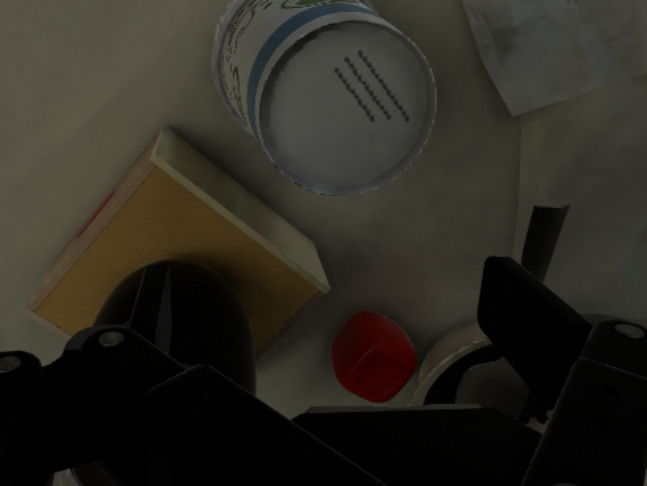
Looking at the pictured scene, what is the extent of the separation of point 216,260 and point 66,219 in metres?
0.119

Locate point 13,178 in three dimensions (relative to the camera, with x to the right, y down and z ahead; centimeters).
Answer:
(-20.3, -4.2, 33.5)

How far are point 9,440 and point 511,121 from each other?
360 mm

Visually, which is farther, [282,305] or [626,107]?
[626,107]

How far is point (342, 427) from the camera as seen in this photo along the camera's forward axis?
0.306ft

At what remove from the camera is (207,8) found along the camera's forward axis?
1.029 feet

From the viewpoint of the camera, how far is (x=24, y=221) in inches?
13.74

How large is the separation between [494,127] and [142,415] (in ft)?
1.112

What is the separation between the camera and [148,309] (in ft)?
0.402

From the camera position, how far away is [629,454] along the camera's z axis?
0.278 ft

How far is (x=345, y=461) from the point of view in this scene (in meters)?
0.077

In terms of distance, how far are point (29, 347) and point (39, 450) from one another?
0.341m

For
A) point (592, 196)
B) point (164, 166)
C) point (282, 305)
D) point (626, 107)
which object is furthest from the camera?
point (592, 196)

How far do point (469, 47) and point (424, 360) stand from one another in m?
0.230

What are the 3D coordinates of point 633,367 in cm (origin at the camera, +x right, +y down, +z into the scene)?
(5.2, 2.1, 11.1)

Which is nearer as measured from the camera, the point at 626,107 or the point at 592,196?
the point at 626,107

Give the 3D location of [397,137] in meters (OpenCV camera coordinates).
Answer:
(0.024, -0.037, 0.197)

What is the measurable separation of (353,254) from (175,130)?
0.152 meters

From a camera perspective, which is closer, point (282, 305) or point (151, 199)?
point (151, 199)

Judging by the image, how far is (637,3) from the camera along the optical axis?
352 mm

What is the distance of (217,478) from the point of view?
9.7 cm

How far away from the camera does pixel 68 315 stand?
0.317 m

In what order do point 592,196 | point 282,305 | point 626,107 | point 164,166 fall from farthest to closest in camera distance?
point 592,196, point 626,107, point 282,305, point 164,166
